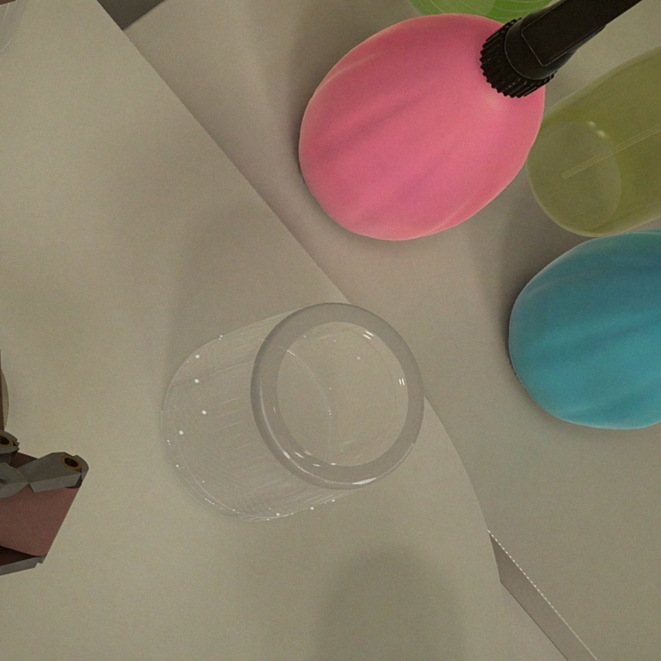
> Estimate, in the real 3D scene, the distance from the point at (76, 489) to the pink spray bottle located at (428, 166). (in centimeters)
25.9
> Can you tell how far the point at (119, 420) is from the camera (centimeters)?
53.0
> Depth estimate for the pink spray bottle located at (428, 166), please. (in centimeters)
53.9
> Which is at a greater distance from the camera, the point at (76, 489) or the point at (447, 601)?
point at (447, 601)
